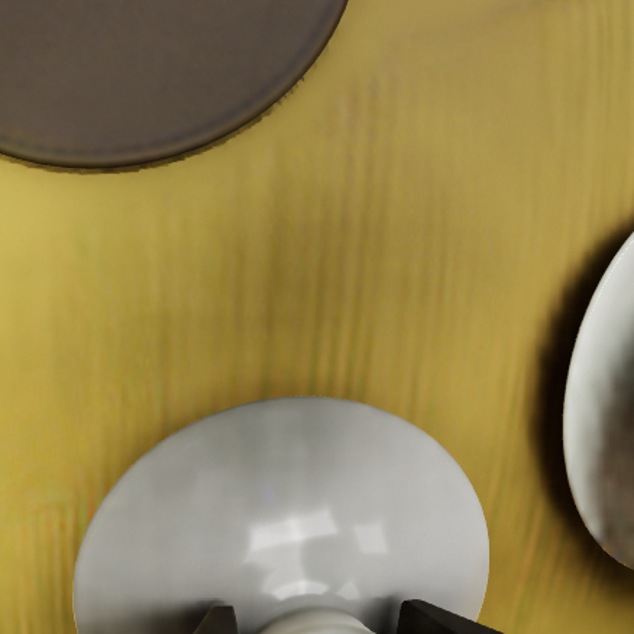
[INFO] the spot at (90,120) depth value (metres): 0.121
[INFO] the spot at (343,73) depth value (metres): 0.132
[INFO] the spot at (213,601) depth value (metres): 0.096
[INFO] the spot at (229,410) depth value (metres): 0.104
